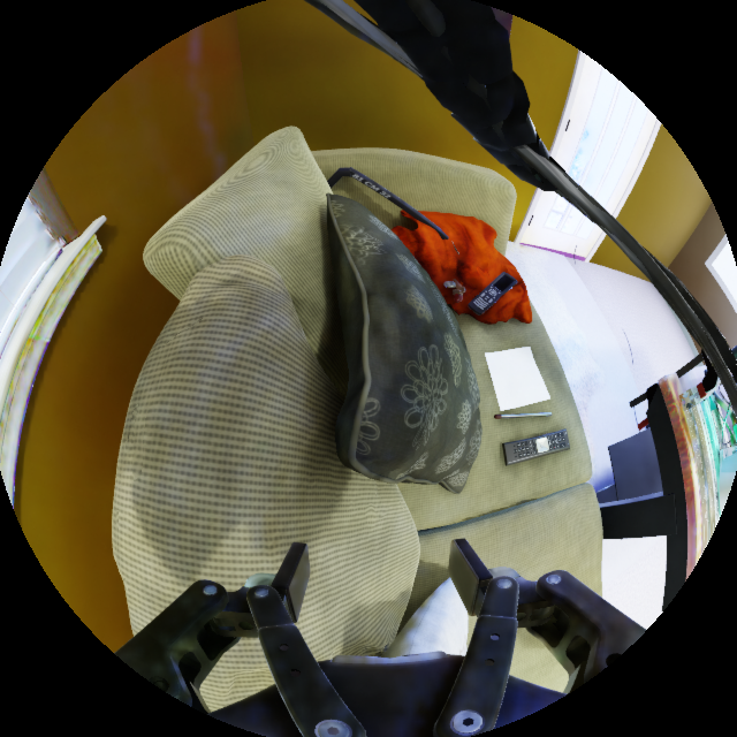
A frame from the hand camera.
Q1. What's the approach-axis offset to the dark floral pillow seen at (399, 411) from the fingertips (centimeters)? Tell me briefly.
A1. About 10.3 cm.

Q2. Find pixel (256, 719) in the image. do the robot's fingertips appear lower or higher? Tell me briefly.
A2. In the image, the robot's fingertips appear higher than pixel (256, 719).

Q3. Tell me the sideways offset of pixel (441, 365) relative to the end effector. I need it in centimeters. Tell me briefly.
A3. Just about 7.6 cm right.

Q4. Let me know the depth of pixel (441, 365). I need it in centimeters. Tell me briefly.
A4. Estimated at 28.8 cm.

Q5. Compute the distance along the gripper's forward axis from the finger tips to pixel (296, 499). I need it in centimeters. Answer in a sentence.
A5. It's 7.9 cm.

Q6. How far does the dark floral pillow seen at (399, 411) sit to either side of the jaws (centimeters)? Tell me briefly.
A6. Best guess: 2.0 cm right.

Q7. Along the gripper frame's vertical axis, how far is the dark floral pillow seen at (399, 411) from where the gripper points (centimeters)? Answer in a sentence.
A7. Go 6.8 cm up.

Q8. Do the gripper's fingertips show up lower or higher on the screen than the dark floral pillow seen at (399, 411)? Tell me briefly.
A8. The gripper's fingertips are lower in the image.

